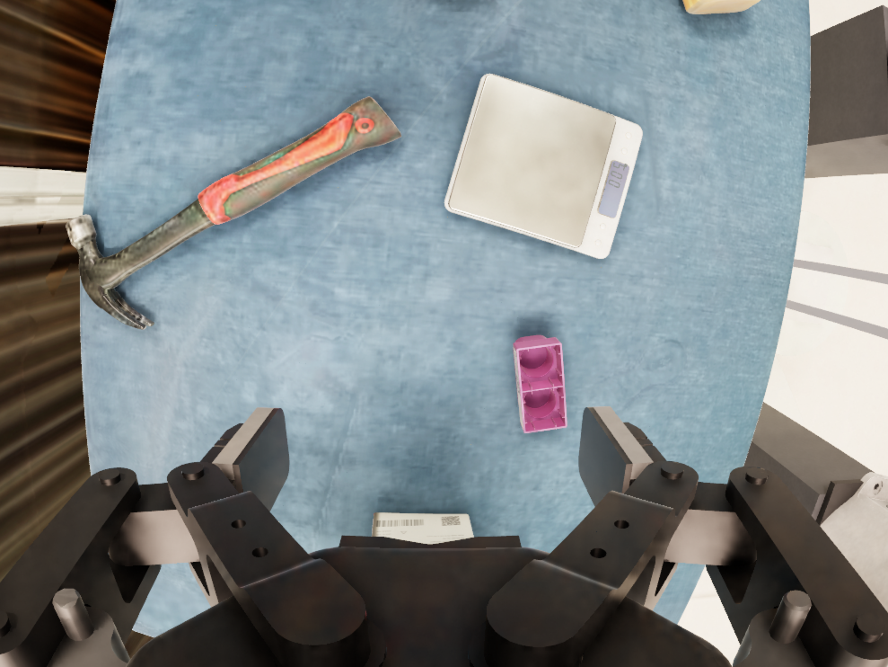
Which way is the digital scale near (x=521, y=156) from the fingertips, left or right, and how far? Right: 5.8 cm
In the gripper's own coordinates, how far up or down is the digital scale from its approach axis? Up: 9.6 cm
To line the hand up with pixel (x=285, y=45), how far left or right, and how far up or down? Left: 11.3 cm; up: 18.6 cm
Tell me whether pixel (x=568, y=21) sits left of the fingers. Write 1 for yes and 0 for no. 0
